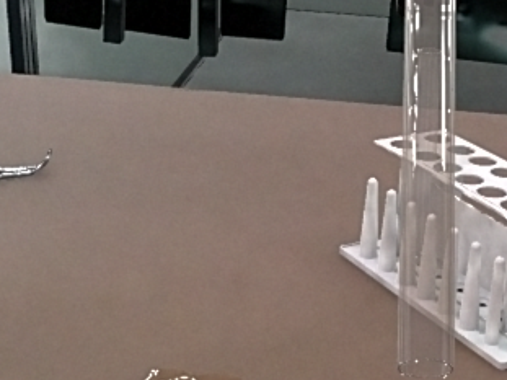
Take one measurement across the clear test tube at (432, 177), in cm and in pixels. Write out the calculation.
Actual size ~ 1.8 cm
Edges: (401, 177), (454, 177)
Size in pixels = 454 - 401 = 53 px
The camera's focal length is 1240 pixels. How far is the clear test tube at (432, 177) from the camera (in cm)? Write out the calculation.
Depth = focal length * actual size / size in pixels = 1240 * 1.8 / 53 = 42.1 cm
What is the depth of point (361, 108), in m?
1.396
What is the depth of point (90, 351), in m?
0.871
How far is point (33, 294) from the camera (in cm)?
94.3
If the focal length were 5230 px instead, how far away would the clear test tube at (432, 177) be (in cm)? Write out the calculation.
Depth = focal length * actual size / size in pixels = 5230 * 1.8 / 53 = 177.6 cm
